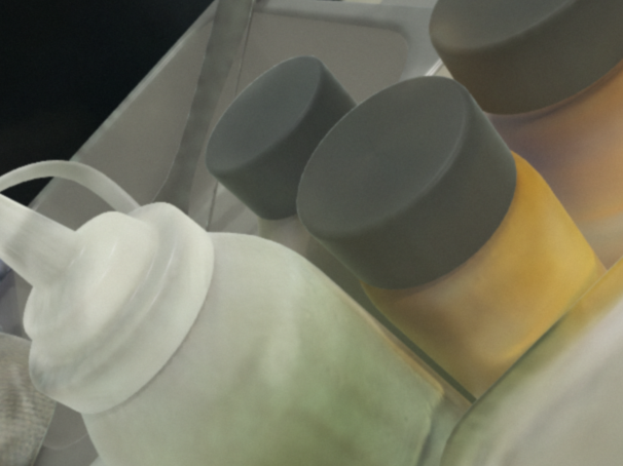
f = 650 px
distance between the surface at (569, 376) and the surface at (478, 448)	2.5 cm
the surface at (155, 163) z-depth	51.5 cm
the surface at (569, 376) camera depth	13.9 cm
